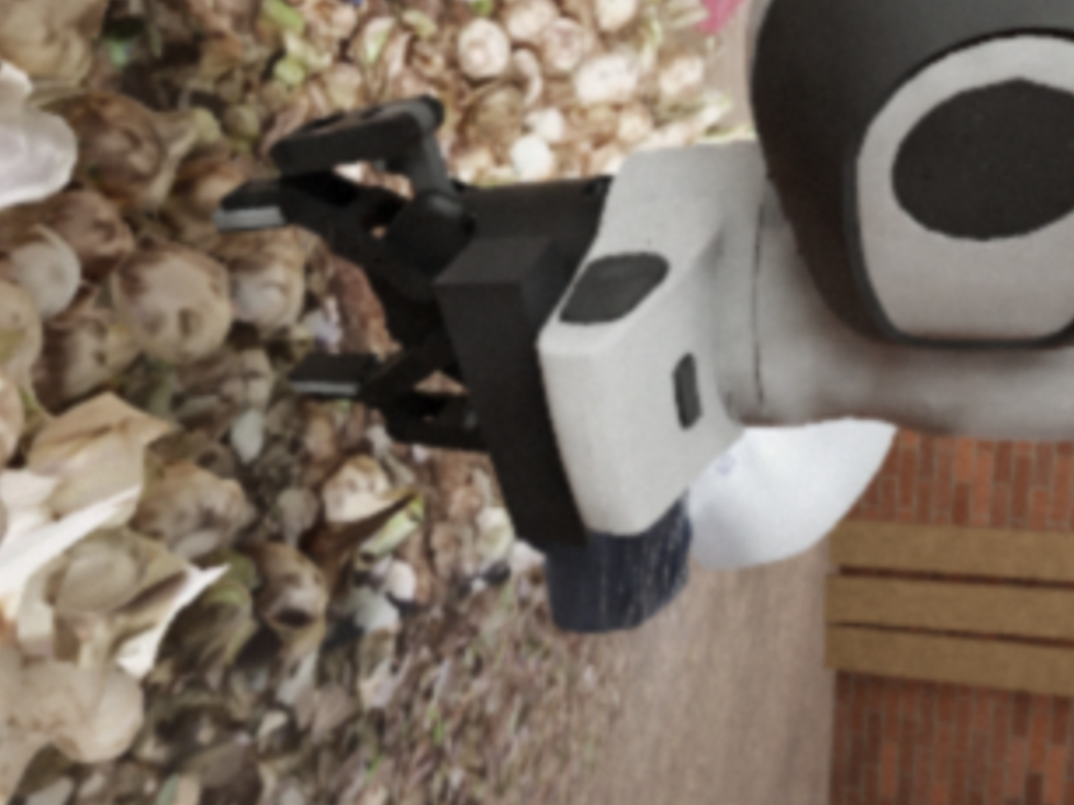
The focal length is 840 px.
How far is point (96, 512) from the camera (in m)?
0.21
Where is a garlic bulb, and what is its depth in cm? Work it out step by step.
Location: (155, 285)
Endpoints: (146, 349), (190, 263)
Span in the image = sqrt((190 - 146)^2 + (349 - 263)^2) = 97 px
Real span: about 4.5 cm
Distance from the camera = focal length * real span / span in the image = 840 * 4.5 / 97 = 39.0 cm
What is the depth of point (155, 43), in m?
0.42
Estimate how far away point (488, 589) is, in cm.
76.2
